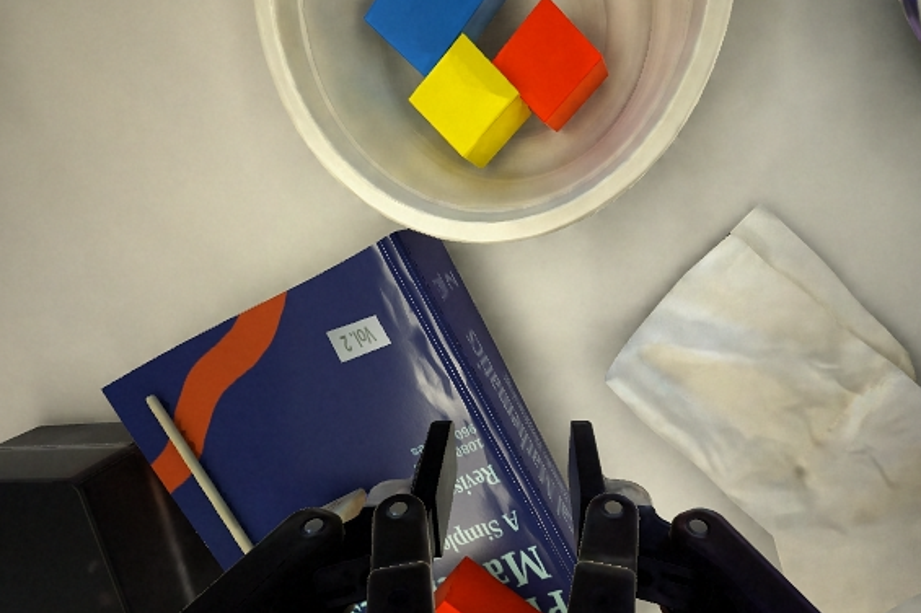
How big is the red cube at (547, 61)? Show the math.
Actual size ≈ 3.8 cm
Edge pixels: (516, 30), (586, 100)
Apparent size = √((586 - 516)² + (100 - 30)²) = 99 px
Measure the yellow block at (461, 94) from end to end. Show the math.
Actual size ≈ 3.8 cm
Edge pixels: (434, 67), (507, 140)
Apparent size = √((507 - 434)² + (140 - 67)²) = 103 px
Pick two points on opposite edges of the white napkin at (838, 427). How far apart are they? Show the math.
Actual size ≈ 9.3 cm
Edge pixels: (746, 513), (911, 361)
Apparent size = √((911 - 746)² + (513 - 361)²) = 224 px
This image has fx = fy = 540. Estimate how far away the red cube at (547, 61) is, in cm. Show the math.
Distance = focal length · actual size / apparent size = 540 · 3.8 / 99 = 20.7 cm
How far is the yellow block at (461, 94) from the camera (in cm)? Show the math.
Distance = focal length · actual size / apparent size = 540 · 3.8 / 103 = 19.9 cm
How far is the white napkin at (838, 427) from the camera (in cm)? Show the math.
Distance = focal length · actual size / apparent size = 540 · 9.3 / 224 = 22.4 cm
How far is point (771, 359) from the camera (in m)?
0.23
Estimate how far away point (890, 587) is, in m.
0.24
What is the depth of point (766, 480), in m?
0.24
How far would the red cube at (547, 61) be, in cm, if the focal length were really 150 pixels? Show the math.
Distance = focal length · actual size / apparent size = 150 · 3.8 / 99 = 5.8 cm
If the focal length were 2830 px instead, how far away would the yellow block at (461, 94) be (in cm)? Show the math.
Distance = focal length · actual size / apparent size = 2830 · 3.8 / 103 = 104.4 cm
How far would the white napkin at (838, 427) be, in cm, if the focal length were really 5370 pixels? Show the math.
Distance = focal length · actual size / apparent size = 5370 · 9.3 / 224 = 223.0 cm
